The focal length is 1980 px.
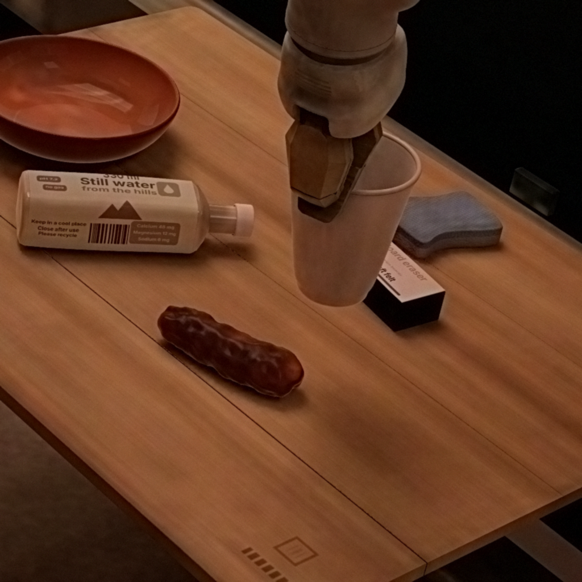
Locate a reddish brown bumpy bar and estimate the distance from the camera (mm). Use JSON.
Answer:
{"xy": [246, 364], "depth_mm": 1604}

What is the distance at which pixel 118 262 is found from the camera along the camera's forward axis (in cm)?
174.4

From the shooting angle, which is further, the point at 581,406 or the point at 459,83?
the point at 459,83

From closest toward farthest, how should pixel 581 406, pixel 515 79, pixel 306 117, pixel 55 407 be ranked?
pixel 306 117
pixel 55 407
pixel 581 406
pixel 515 79

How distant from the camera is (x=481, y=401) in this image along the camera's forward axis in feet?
5.454

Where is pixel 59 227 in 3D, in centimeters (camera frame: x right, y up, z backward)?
(-20.1, 5.5, -172.3)

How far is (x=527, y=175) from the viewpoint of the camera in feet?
6.874

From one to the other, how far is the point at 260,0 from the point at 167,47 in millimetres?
270

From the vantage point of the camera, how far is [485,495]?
1.557 m

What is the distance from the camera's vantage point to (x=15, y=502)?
2.147 metres

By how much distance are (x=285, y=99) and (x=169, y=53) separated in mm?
699

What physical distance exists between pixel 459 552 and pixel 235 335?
0.876 ft

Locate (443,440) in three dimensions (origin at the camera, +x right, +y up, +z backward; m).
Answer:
(0.123, -0.121, -1.608)

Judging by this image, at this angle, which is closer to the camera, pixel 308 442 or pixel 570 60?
pixel 308 442

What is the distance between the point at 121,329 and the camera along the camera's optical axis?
1659mm

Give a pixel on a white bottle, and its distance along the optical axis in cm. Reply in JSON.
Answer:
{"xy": [123, 199], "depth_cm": 173.4}

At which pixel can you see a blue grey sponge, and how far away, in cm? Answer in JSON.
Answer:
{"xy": [457, 212], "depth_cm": 187.7}

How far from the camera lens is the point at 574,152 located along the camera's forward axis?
6.734 feet

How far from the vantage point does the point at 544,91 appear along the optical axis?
2060mm

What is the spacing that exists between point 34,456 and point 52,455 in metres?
0.019
